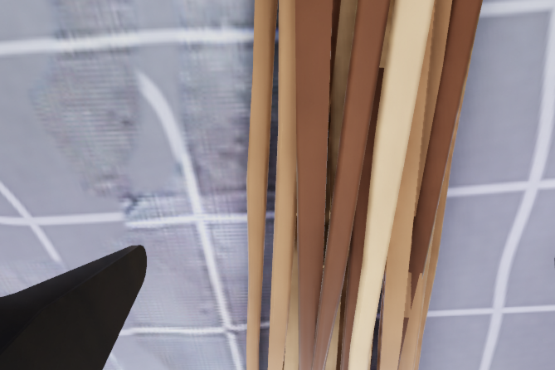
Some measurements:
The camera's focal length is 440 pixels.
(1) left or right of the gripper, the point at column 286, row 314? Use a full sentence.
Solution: Aligning the TCP with the point at column 286, row 314 requires a shift to the left.
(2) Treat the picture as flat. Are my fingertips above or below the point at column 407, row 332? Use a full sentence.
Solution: In the picture, the fingertips are above the point at column 407, row 332.
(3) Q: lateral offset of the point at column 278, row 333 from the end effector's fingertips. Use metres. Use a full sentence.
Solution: The side-to-side move that centers the gripper on the point at column 278, row 333 is 0.016 metres to the left.
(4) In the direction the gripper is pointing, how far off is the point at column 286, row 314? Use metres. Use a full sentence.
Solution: Along the tool axis, the point at column 286, row 314 sits beyond the tool tip by 0.019 metres.
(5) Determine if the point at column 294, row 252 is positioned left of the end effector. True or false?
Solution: True.
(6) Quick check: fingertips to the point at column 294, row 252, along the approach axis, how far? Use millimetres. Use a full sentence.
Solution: The forward offset of the point at column 294, row 252 from the gripper's fingertips along the approach axis is 15 millimetres.
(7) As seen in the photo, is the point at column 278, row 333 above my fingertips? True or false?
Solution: False.
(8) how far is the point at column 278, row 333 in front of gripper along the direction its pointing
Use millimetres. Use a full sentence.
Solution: The forward distance from the fingertips along the gripper's axis to the point at column 278, row 333 is 22 millimetres.
